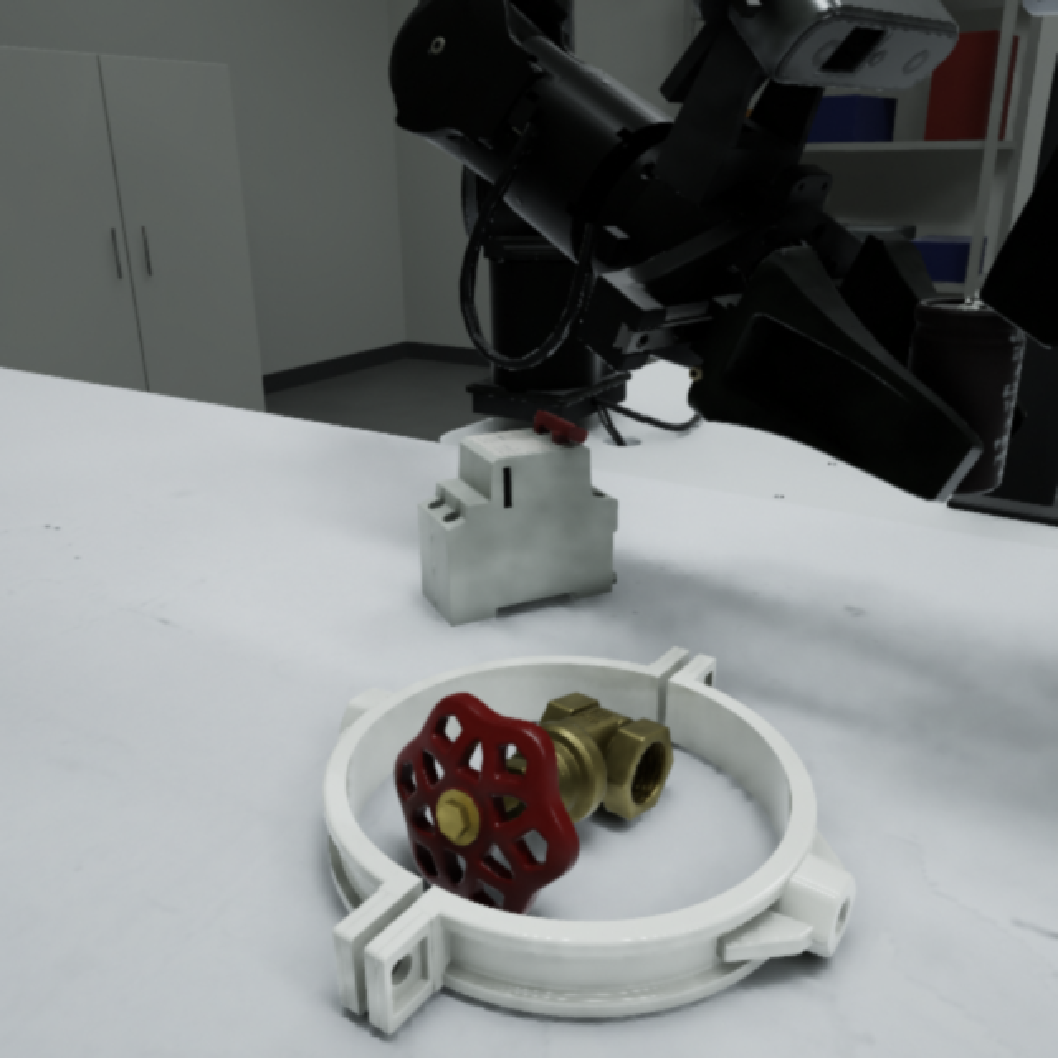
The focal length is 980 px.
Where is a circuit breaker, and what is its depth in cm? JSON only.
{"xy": [526, 480], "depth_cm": 36.4}
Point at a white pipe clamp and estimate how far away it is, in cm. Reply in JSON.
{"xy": [743, 918], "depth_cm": 20.2}
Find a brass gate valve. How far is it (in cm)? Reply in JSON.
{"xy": [586, 741], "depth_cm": 24.6}
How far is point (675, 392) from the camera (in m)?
0.78
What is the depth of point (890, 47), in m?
0.28
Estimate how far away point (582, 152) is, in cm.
31.8
